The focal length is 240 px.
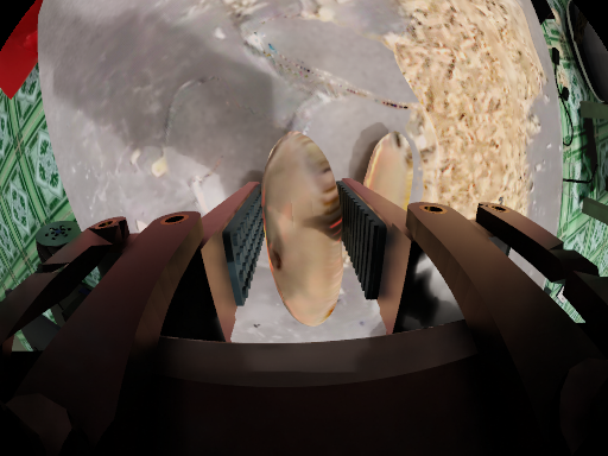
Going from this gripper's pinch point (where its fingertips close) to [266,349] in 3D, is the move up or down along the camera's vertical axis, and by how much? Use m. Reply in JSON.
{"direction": "down", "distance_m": 0.022}

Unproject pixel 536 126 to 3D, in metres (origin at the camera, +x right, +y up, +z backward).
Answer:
(0.216, 0.094, -0.137)

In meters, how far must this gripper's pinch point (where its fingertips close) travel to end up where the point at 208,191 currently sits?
0.08

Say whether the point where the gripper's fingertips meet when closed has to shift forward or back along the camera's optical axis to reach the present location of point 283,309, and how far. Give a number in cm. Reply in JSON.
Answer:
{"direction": "forward", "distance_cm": 8.2}

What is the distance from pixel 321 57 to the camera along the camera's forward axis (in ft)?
0.41

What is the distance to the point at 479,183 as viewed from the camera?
0.15 m

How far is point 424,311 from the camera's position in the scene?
0.05m

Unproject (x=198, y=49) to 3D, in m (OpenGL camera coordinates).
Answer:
(-0.069, 0.117, -0.118)

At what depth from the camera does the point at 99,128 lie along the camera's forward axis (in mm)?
131

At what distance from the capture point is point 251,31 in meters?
0.12

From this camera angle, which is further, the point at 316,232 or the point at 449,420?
the point at 316,232

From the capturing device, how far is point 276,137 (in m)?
0.14

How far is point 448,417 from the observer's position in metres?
0.01

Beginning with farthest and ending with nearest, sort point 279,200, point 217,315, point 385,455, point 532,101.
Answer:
point 532,101
point 279,200
point 217,315
point 385,455

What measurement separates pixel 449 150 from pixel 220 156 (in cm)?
15.9

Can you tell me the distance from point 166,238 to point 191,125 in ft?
0.44

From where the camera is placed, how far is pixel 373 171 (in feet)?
0.45

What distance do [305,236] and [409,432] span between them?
7.8 centimetres

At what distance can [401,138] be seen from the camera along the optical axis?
0.13m

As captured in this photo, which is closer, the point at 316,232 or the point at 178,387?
the point at 178,387

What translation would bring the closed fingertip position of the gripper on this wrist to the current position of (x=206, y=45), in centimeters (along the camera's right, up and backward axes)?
(-6.3, 10.9, -0.6)

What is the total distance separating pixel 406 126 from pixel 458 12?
10.7 cm

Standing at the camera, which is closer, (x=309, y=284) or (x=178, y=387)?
(x=178, y=387)

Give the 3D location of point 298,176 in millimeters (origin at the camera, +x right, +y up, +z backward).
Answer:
(-2, 18, -83)

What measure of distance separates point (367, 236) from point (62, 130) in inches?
10.12

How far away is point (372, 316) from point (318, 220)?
150mm

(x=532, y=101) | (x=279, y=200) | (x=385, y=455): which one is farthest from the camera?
(x=532, y=101)
